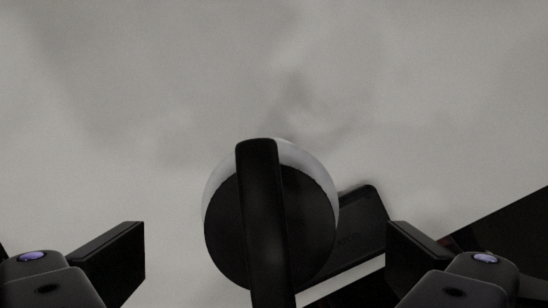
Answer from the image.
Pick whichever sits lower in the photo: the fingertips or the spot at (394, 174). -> The fingertips.
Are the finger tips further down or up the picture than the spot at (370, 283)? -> Up.
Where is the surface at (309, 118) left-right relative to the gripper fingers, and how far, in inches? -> right 1.8
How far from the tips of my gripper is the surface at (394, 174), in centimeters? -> 31.8
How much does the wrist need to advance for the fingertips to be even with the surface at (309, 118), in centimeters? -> 27.7
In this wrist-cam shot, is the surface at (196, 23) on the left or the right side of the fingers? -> left
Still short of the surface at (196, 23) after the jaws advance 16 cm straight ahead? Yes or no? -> Yes.
